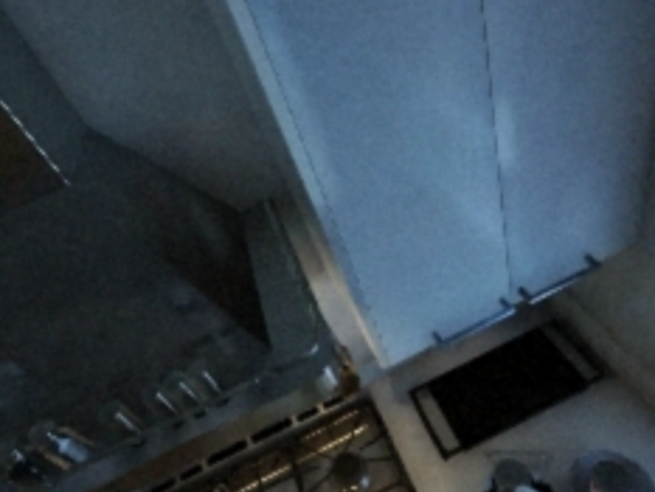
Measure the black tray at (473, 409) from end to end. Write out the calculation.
Physical span ≈ 51.6 cm
Endpoints: (425, 427), (581, 348)
Apparent span = √((581 - 425)² + (427 - 348)²) = 175 px
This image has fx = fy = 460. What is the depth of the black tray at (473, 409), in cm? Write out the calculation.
Depth = focal length · physical span / apparent span = 460 · 51.6 / 175 = 135.6 cm
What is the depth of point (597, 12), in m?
0.677
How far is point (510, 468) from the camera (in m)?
1.039
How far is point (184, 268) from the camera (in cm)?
71.9
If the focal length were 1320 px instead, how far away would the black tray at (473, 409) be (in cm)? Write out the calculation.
Depth = focal length · physical span / apparent span = 1320 · 51.6 / 175 = 389.2 cm
